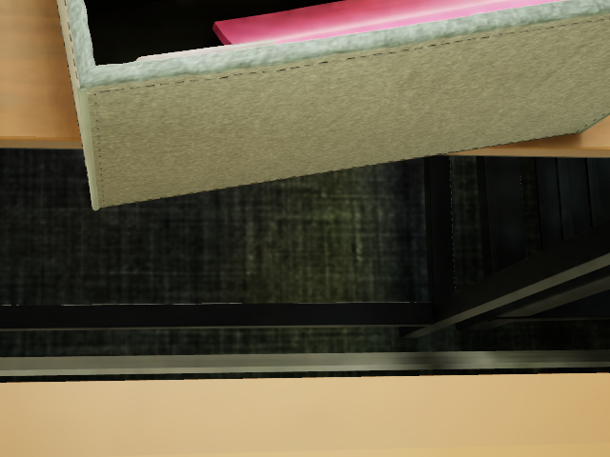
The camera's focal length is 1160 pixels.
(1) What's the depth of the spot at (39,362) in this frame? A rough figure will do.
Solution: ~102 centimetres
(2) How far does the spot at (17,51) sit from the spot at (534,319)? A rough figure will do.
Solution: ~76 centimetres
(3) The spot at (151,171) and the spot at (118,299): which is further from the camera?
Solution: The spot at (118,299)
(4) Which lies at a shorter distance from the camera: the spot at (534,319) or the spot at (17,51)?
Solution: The spot at (17,51)
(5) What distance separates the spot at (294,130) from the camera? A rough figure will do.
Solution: ~33 centimetres
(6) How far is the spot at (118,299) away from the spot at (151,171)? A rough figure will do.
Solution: ~80 centimetres
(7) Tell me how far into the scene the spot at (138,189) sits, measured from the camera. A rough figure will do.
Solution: ~36 centimetres
